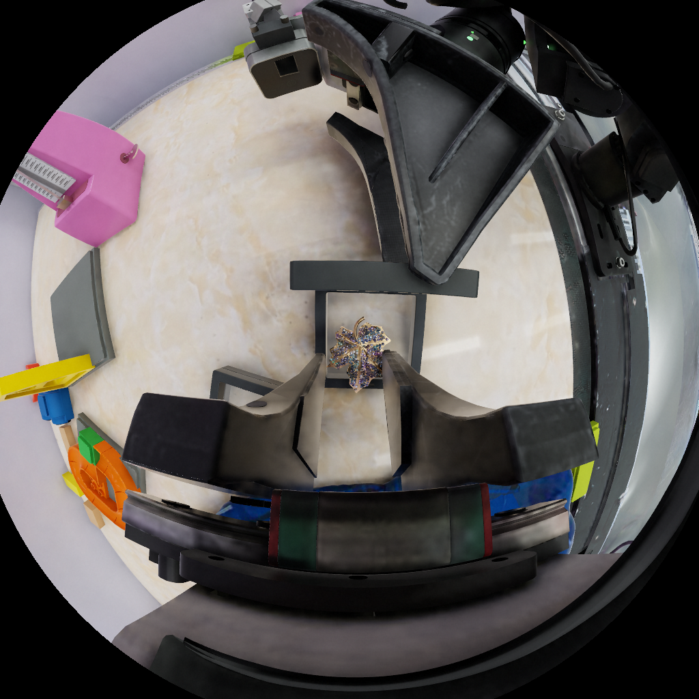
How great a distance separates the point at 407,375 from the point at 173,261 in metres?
0.208

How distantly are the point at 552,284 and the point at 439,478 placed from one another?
206mm

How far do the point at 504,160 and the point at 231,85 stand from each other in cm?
29.9

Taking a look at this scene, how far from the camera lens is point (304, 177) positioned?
0.556 feet

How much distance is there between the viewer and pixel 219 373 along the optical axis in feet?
0.541

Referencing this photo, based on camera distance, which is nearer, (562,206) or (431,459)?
(431,459)

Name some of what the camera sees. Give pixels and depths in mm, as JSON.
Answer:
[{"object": "grey building plate", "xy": [69, 308], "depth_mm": 172}, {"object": "brooch", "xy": [362, 352], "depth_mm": 146}, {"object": "yellow toy", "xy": [65, 373], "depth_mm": 145}, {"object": "green toy brick", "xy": [87, 442], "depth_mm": 171}, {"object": "pink metronome", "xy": [110, 179], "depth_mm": 127}]

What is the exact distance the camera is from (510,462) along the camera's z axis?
31 mm

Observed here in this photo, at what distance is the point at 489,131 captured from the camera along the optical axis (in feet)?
0.203

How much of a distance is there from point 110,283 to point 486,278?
0.350m

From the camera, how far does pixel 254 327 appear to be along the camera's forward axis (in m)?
0.183

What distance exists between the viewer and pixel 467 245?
7.5 cm

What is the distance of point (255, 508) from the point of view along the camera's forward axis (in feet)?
0.563

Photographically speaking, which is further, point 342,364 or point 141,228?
point 141,228

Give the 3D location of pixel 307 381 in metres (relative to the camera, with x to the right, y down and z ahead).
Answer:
(-0.017, 0.013, 0.102)

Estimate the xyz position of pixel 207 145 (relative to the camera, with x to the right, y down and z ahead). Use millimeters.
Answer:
(-134, -193, 166)

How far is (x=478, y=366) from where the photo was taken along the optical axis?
181mm

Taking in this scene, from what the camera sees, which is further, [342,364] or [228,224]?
[228,224]
